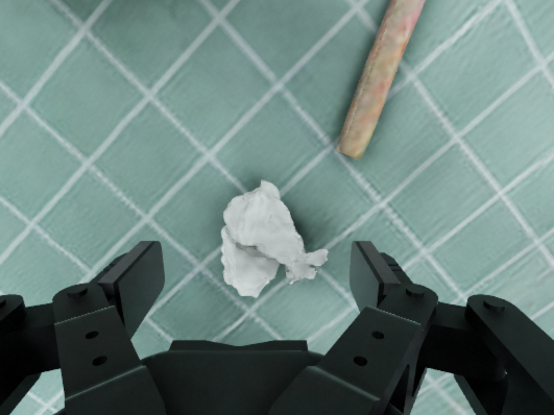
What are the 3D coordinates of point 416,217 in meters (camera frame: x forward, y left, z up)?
(0.172, -0.073, -0.005)

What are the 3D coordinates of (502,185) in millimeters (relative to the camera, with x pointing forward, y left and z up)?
(168, -114, 11)

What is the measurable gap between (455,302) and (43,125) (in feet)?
0.776

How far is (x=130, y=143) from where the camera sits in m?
0.164

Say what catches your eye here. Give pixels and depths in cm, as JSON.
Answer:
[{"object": "crumpled tissue", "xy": [259, 233], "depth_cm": 14.2}, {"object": "wooden stick", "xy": [360, 117], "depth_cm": 14.7}]

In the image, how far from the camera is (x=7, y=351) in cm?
8.5

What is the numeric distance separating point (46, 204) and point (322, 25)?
0.163 m

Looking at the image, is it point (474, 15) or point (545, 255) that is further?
point (545, 255)

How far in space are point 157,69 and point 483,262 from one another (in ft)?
0.640

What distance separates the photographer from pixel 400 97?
0.514ft

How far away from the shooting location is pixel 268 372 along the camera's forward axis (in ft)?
0.215

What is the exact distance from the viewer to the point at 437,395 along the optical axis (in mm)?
206

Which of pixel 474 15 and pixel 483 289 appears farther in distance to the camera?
pixel 483 289

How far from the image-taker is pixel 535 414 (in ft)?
0.204

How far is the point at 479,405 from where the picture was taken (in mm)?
81

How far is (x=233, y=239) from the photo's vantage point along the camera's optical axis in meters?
0.152

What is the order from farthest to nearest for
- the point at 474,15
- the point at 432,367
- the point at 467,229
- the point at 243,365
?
the point at 467,229 > the point at 474,15 > the point at 432,367 > the point at 243,365

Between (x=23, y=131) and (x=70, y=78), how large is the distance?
0.119 feet
